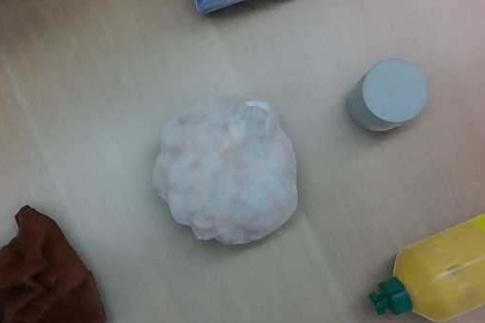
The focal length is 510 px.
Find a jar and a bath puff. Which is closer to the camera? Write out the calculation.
Jar: pixel (360, 118), depth ≈ 44.4 cm
Bath puff: pixel (209, 175), depth ≈ 38.1 cm
Depths: 38.1 < 44.4
Closer: bath puff
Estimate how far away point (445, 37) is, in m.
0.465
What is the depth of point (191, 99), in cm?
46.5
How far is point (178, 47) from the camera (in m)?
0.470
